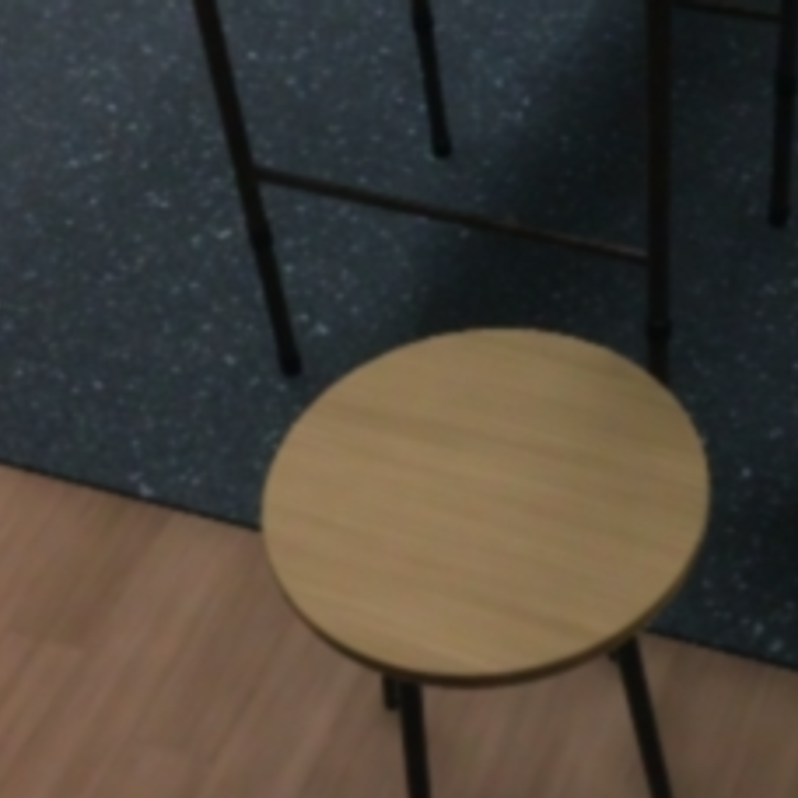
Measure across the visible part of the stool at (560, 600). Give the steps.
Actual size: about 25.9 cm
Edges: (332, 649), (689, 573)
Apparent size = sqrt((689 - 332)^2 + (649 - 573)^2) = 365 px
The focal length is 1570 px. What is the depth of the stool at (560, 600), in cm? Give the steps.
Depth = focal length * actual size / apparent size = 1570 * 25.9 / 365 = 111.4 cm
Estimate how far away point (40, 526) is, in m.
1.805
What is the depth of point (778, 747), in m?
1.515
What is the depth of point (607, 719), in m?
1.557
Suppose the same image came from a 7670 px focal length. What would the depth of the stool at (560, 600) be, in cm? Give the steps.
Depth = focal length * actual size / apparent size = 7670 * 25.9 / 365 = 544.3 cm
